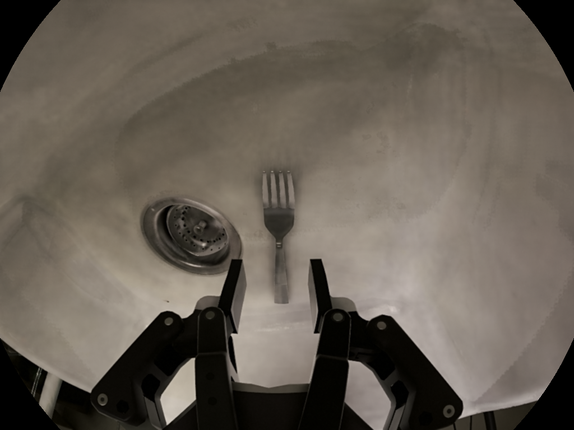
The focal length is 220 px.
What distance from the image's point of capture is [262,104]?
0.13 metres

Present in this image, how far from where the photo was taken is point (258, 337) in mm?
283

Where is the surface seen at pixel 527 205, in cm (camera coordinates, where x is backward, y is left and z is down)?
(-6.6, -13.6, -0.5)

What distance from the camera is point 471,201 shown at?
11.8 cm

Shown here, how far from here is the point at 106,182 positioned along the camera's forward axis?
0.16 meters

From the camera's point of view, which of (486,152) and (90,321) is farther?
(90,321)

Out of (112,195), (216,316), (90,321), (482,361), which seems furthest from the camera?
(90,321)

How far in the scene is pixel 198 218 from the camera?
0.24m

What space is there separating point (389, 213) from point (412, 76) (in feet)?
0.39

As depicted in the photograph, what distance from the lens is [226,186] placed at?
16.7 centimetres

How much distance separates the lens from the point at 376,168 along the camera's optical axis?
154 mm

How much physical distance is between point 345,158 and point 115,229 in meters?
0.26

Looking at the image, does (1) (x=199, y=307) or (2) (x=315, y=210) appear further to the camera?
(2) (x=315, y=210)

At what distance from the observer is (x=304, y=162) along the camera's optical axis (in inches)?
6.04

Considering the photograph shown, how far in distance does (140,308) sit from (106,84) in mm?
377

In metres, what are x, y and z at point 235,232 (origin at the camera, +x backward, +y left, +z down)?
(-0.199, 0.049, 0.017)

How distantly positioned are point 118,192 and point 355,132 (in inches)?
8.59

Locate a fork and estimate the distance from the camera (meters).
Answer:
(279, 216), 0.182 meters
